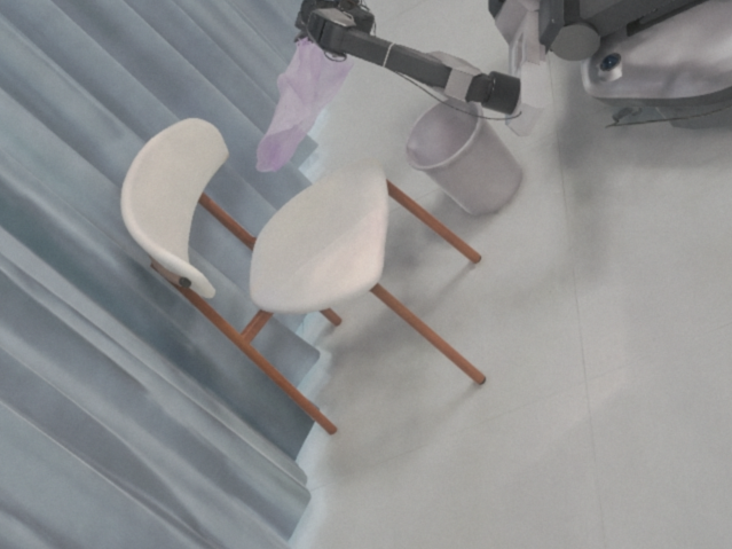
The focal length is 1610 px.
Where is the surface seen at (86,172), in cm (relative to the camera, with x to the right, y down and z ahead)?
(-63.0, -23.0, 360.3)

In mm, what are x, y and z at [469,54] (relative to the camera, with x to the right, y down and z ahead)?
(288, -616, 4523)

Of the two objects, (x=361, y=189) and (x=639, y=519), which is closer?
(x=639, y=519)

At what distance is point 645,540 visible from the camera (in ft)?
10.68

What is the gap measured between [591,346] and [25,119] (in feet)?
4.43

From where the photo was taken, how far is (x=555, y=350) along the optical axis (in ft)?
12.12

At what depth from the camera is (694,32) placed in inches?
141.72

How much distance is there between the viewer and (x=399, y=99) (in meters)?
4.60

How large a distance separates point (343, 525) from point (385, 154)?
117.3 centimetres

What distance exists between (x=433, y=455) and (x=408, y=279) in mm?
575

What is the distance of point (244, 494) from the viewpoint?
3.69 metres

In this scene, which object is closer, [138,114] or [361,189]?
[361,189]

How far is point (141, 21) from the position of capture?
4042 millimetres

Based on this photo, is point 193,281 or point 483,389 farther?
point 483,389

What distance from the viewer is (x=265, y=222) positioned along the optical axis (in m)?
4.26

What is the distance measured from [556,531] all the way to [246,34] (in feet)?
6.14

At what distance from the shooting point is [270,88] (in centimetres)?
466.4
